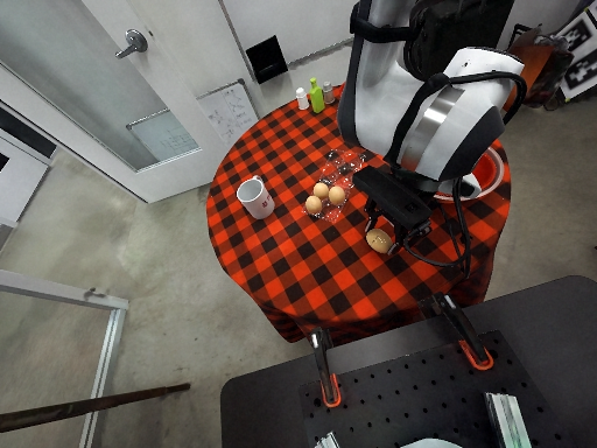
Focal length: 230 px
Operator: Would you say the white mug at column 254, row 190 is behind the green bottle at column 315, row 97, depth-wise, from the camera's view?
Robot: no
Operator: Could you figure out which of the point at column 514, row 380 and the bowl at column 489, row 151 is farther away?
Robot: the bowl at column 489, row 151
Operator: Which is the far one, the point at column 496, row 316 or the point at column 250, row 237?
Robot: the point at column 250, row 237
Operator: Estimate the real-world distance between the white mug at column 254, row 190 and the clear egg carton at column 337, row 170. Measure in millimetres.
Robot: 262 millimetres
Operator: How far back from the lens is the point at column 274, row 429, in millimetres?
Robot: 346 millimetres
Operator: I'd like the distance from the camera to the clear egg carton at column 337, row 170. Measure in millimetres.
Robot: 694 millimetres
